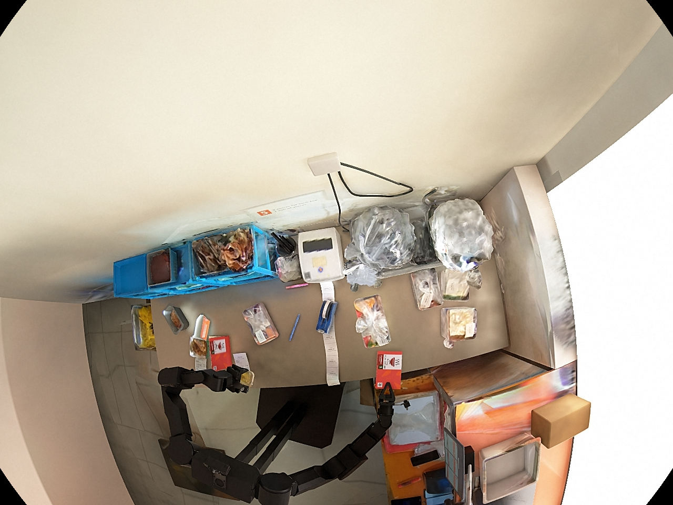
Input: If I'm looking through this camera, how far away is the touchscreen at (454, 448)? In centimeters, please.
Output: 71.2 cm.
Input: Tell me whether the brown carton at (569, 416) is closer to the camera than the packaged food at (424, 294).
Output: Yes.
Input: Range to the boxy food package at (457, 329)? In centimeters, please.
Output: 102.7 cm.
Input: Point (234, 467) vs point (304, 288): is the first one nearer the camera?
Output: Yes.
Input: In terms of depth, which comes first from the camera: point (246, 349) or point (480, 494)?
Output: Point (480, 494).
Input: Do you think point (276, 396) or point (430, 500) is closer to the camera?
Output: Point (430, 500).
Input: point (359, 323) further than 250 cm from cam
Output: No.
